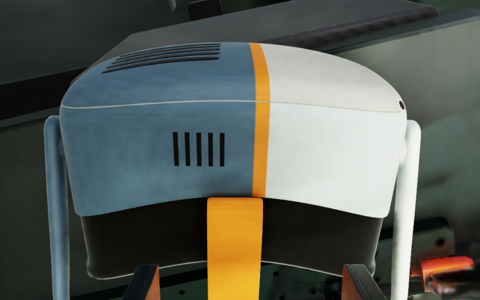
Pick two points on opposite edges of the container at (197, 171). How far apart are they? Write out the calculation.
Real size ≈ 18.6 cm
Endpoints: (45, 171), (418, 171)
Size in the image = 418 − 45 = 373 px
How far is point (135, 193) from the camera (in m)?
0.190
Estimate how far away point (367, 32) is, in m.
0.283
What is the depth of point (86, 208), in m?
0.203
